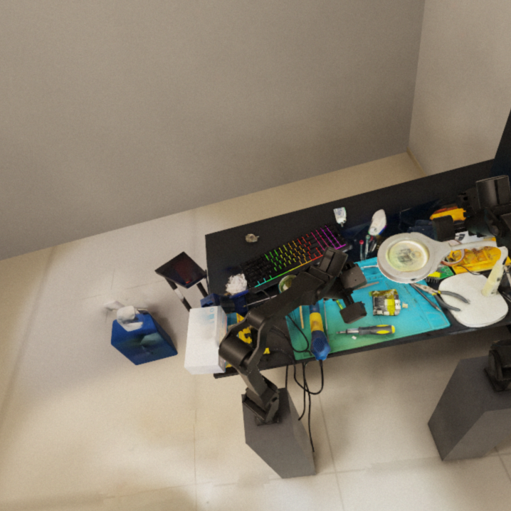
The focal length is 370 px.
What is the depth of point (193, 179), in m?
2.529
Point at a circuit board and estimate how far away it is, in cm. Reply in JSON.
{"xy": [381, 302], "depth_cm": 116.5}
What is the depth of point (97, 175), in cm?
246.2
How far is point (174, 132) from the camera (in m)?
2.244
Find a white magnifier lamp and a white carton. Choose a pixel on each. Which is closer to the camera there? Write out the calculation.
White magnifier lamp: pixel (411, 249), depth ≈ 90.8 cm
White carton: pixel (206, 354), depth ≈ 104.8 cm
Depths: 90.8 < 104.8
Answer: white magnifier lamp
